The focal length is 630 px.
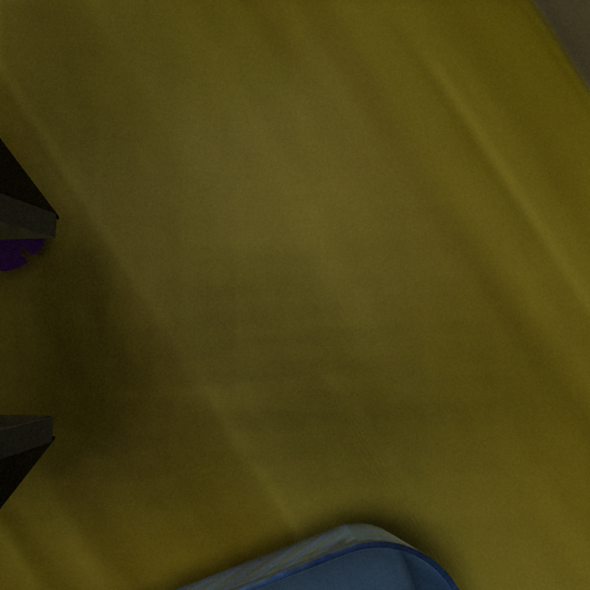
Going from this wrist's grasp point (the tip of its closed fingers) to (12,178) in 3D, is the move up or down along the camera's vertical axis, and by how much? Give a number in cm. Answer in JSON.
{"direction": "up", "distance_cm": 3.4}

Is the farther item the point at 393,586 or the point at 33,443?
the point at 393,586

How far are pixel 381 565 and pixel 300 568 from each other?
0.051m

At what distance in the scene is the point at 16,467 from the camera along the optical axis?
0.452 ft

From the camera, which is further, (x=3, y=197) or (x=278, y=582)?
(x=278, y=582)

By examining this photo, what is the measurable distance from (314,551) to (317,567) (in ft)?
0.102

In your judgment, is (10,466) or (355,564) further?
(355,564)

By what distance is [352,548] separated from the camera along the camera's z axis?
0.173 metres

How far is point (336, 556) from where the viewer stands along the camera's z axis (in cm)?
17.3

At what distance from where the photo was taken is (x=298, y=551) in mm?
193

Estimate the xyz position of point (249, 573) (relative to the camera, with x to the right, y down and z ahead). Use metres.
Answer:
(-0.014, 0.083, 0.187)

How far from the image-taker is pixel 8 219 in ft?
0.443

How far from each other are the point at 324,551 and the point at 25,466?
0.282 feet

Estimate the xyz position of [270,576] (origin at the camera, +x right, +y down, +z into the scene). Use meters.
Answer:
(-0.007, 0.078, 0.173)

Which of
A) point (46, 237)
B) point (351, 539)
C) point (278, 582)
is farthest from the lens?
point (278, 582)

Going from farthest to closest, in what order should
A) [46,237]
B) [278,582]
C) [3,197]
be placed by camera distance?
[278,582] → [46,237] → [3,197]

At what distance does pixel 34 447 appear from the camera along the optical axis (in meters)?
0.144

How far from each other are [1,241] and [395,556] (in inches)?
6.70

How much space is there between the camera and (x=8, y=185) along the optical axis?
136 millimetres

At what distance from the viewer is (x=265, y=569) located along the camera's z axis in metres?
0.185

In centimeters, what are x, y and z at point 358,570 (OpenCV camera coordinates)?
(2.1, 9.3, 21.1)

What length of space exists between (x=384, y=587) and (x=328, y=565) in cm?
2.0

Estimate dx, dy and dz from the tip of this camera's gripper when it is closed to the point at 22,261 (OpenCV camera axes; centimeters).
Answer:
(-1.9, -1.9, 5.4)

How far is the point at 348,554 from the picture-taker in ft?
0.692

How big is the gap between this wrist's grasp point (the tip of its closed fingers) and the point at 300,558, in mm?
104

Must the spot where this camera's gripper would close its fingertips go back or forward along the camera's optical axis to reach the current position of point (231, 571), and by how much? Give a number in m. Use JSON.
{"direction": "forward", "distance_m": 0.045}
